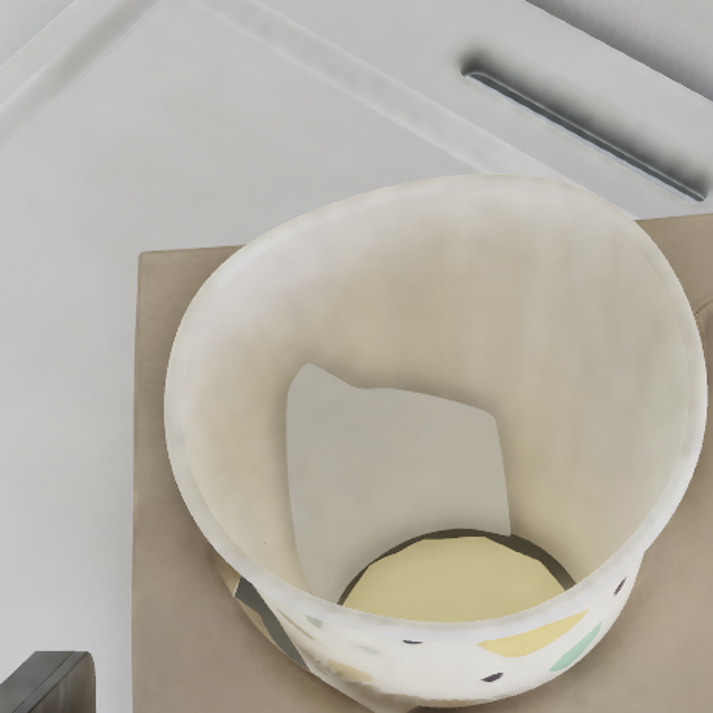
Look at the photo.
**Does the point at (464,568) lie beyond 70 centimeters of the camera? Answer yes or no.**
no

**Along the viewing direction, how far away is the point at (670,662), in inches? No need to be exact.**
about 9 inches

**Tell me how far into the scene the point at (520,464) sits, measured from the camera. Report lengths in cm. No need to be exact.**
about 30 centimeters

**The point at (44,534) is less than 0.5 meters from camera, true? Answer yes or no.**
yes

